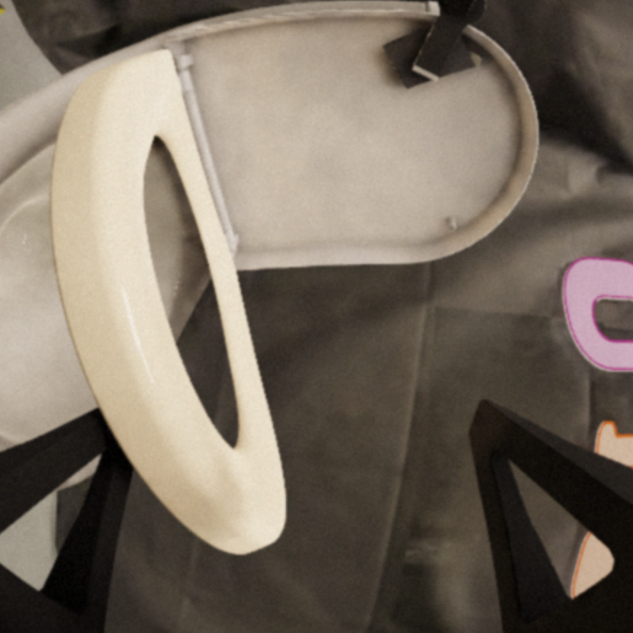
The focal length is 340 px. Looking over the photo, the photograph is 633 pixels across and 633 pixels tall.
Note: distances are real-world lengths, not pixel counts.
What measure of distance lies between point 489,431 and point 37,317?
43.7cm

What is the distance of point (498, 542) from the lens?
0.066m

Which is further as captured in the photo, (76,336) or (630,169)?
(630,169)

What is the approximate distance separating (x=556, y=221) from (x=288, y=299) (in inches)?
25.60

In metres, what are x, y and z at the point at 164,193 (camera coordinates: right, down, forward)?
(-0.173, -0.141, 0.347)

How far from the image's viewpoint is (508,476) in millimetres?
73

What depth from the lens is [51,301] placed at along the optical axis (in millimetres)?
330

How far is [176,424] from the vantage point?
77mm

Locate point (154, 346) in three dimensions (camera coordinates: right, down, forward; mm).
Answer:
(-39, 7, 75)

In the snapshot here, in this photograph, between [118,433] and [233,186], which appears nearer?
[118,433]

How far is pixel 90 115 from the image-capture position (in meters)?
0.072

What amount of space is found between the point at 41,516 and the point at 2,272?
52.4 centimetres

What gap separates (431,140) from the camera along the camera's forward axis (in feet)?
1.138

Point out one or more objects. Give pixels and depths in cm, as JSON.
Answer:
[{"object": "white toilet lid", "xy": [430, 141], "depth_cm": 34.9}, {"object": "cream toilet seat", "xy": [137, 330], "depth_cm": 7.1}]

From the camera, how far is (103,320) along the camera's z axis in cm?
6.6

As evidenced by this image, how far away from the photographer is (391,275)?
0.652m

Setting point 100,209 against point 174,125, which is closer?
point 100,209

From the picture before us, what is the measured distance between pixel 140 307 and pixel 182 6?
674mm
